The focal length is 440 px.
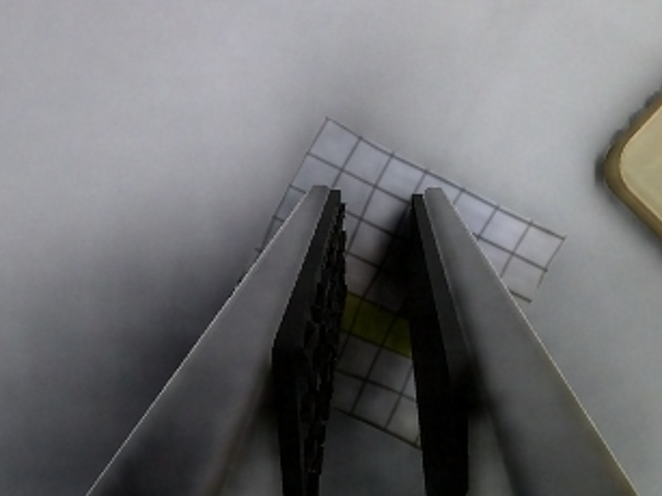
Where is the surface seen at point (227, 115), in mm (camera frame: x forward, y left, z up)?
(97, 21, 29)

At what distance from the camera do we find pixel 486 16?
0.089 m

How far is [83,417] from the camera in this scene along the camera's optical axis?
10.4cm

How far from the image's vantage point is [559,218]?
8.9 cm

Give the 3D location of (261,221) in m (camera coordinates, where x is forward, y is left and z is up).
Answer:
(0.097, 0.013, 0.007)

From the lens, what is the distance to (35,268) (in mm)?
103

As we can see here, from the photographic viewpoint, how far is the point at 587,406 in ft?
0.298

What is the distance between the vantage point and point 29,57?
10.1cm

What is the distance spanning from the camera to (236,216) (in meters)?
0.098

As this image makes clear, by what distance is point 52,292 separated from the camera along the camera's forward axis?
0.103m

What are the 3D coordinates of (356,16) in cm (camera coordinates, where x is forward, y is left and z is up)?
(9.3, -0.7, 5.1)

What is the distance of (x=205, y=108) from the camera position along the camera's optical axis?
0.097 m

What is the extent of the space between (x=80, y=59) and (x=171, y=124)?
23 mm

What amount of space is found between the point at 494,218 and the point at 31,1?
0.109m

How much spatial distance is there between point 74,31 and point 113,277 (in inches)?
2.08

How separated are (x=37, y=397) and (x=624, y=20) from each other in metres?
0.151

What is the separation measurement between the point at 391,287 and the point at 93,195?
6.6cm

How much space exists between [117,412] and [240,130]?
0.066 meters
